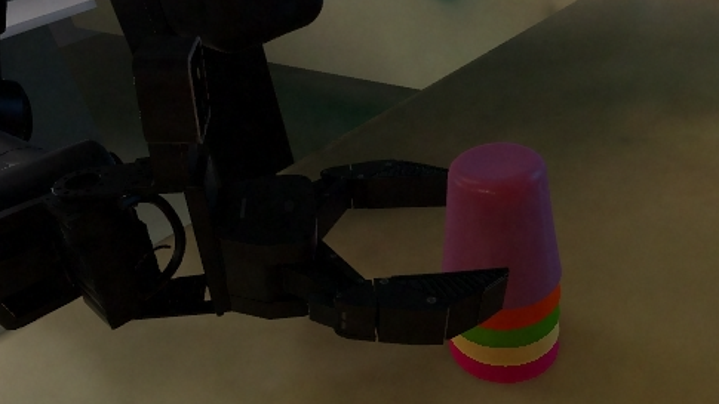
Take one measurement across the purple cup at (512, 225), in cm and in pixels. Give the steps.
Actual span ≈ 6.5 cm
Edge pixels: (444, 225), (554, 225)
Span in pixels = 554 − 444 = 110 px
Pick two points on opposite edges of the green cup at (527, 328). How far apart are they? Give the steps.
Actual span ≈ 5.7 cm
Edge pixels: (474, 343), (557, 320)
Span in pixels = √((557 − 474)² + (343 − 320)²) = 86 px
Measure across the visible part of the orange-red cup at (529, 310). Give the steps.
Actual span ≈ 5.1 cm
Edge pixels: (491, 328), (560, 297)
Span in pixels = √((560 − 491)² + (328 − 297)²) = 76 px
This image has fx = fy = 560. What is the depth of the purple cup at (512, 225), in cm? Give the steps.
Distance from the camera = focal length × actual span ÷ span in pixels = 560 × 6.5 ÷ 110 = 33.1 cm
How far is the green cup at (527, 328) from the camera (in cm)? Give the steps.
Distance from the camera = focal length × actual span ÷ span in pixels = 560 × 5.7 ÷ 86 = 37.1 cm
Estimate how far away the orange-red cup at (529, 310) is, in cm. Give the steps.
Distance from the camera = focal length × actual span ÷ span in pixels = 560 × 5.1 ÷ 76 = 37.6 cm
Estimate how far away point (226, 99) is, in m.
0.87
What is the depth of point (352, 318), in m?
0.29
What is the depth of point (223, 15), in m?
0.65
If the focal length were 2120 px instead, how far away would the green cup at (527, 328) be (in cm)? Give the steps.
Distance from the camera = focal length × actual span ÷ span in pixels = 2120 × 5.7 ÷ 86 = 140.5 cm
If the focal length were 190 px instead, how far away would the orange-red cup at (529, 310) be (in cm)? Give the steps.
Distance from the camera = focal length × actual span ÷ span in pixels = 190 × 5.1 ÷ 76 = 12.7 cm
